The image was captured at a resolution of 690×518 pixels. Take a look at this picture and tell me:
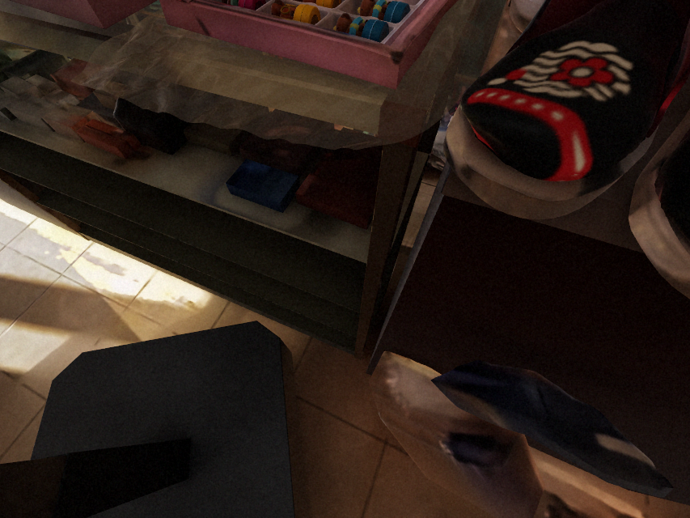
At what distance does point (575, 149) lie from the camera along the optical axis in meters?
0.120

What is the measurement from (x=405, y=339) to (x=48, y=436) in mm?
895

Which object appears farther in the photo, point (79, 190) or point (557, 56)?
point (79, 190)

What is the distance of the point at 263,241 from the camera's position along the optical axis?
688 millimetres

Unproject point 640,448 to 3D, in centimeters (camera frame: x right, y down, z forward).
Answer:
(48.9, 31.6, 49.5)

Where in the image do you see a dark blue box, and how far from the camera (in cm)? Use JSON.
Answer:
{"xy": [259, 184], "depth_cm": 44.7}

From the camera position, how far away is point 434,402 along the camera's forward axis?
52.0 centimetres

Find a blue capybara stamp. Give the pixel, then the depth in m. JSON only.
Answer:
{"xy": [356, 29], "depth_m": 0.200}

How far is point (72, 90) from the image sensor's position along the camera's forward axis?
1.946 feet

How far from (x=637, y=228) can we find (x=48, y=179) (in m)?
1.183

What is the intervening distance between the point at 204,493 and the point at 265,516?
5.81 inches

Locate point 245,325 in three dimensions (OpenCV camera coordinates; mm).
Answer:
(-287, 191, 819)

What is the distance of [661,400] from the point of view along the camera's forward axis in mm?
328

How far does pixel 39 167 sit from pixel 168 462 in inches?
34.91

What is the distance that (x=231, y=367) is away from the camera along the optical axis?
76.4 centimetres

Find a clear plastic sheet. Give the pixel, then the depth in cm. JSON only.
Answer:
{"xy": [229, 97], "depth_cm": 19.7}

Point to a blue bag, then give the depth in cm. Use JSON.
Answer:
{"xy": [580, 428], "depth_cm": 29.0}

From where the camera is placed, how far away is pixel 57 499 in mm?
355

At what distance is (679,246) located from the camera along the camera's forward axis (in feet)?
0.404

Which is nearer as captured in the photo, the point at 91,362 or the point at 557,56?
the point at 557,56

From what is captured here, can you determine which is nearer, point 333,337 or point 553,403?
point 553,403
